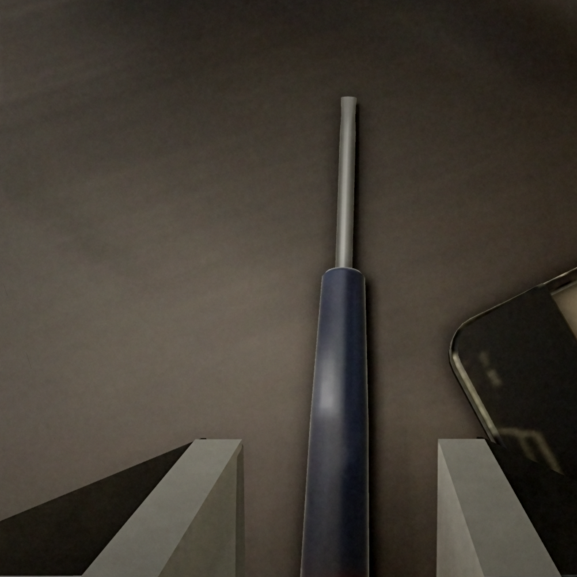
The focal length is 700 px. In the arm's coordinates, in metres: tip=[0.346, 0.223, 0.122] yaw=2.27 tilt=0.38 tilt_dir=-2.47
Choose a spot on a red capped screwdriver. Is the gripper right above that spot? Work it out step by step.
Red capped screwdriver: at (336, 438)
Where the gripper would land: (345, 531)
Gap right in the image ≈ -0.001 m
Gap up in the image ≈ 0.017 m
Image right, in the arm's axes = (cos(yaw), sin(yaw)) = (cos(2.27), sin(2.27)) = (-0.644, 0.765)
Image up, in the arm's axes = (-sin(yaw), cos(yaw)) = (-0.765, -0.644)
Move = gap right * image right + gap up * image up = -0.001 * (-0.644, 0.765) + 0.017 * (-0.765, -0.644) = (-0.012, -0.012) m
Target = tip + move = (0.346, 0.223) + (-0.012, -0.012) = (0.334, 0.211) m
Length of the move = sqrt((-0.012)^2 + (-0.012)^2) = 0.017 m
Lined up (within 0.02 m)? 0.017 < 0.02, so yes
